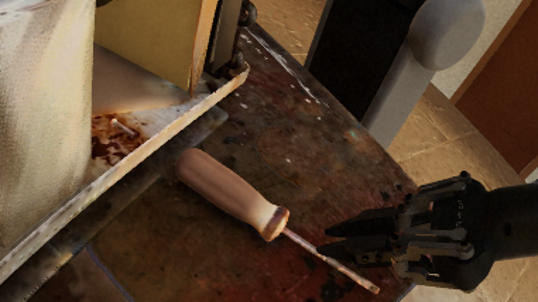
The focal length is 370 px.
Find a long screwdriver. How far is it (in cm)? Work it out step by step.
Location: (254, 208)
Endpoints: (179, 157), (375, 293)
Size in pixels = √((375 - 179)² + (293 - 157)²) = 239 px
Physical size ≈ 20.0 cm
Depth = focal length · physical size / size in pixels = 370 · 20.0 / 239 = 31.0 cm
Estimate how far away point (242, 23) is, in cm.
32.1
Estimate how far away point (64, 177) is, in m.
0.194
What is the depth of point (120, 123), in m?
0.269
